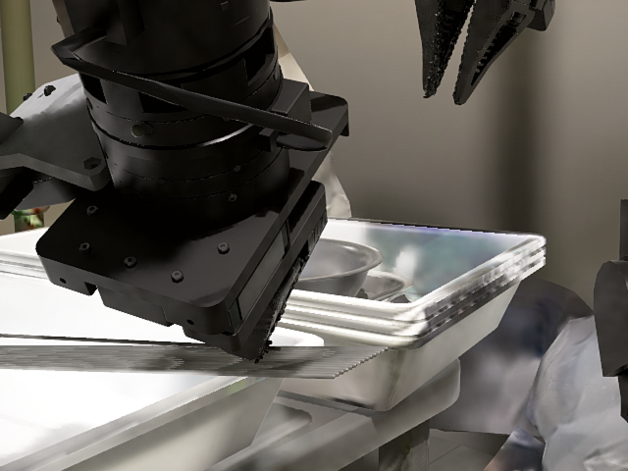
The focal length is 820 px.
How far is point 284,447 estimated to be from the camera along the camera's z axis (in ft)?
1.488

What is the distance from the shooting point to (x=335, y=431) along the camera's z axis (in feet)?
1.560

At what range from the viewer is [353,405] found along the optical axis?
19.85 inches

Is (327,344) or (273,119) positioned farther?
(327,344)

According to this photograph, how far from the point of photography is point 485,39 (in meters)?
0.525

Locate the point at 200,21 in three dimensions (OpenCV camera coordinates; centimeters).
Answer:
(-2.8, -5.2, 19.8)

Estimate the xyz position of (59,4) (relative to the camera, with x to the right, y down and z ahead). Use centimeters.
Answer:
(-6.3, -5.7, 20.3)

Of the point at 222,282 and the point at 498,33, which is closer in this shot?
the point at 222,282

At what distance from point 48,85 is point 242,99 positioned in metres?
0.116

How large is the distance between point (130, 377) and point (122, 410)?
2.4 cm

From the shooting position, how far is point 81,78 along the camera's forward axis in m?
0.223

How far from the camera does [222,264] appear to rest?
0.777ft

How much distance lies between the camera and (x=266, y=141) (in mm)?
232

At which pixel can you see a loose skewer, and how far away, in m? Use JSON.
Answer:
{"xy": [49, 338], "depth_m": 0.409}

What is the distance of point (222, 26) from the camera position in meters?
0.203

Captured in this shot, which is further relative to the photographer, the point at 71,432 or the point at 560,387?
the point at 560,387

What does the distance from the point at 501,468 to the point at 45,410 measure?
60.4 centimetres

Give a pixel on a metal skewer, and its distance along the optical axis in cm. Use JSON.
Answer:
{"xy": [346, 369], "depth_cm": 35.9}

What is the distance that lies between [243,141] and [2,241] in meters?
0.499
